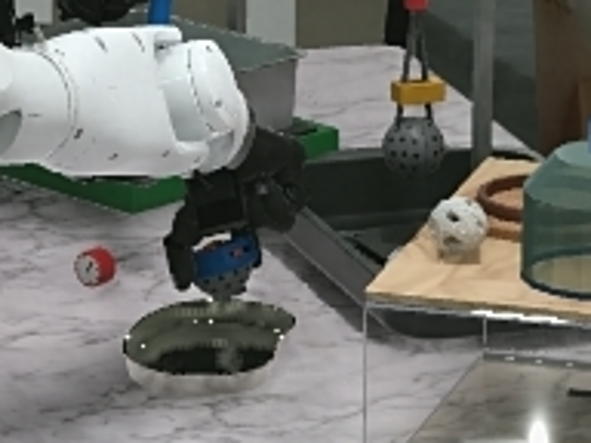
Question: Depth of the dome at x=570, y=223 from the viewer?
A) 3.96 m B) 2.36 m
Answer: A) 3.96 m

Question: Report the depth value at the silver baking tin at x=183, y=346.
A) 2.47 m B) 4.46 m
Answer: B) 4.46 m

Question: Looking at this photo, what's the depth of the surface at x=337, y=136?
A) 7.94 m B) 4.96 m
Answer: B) 4.96 m

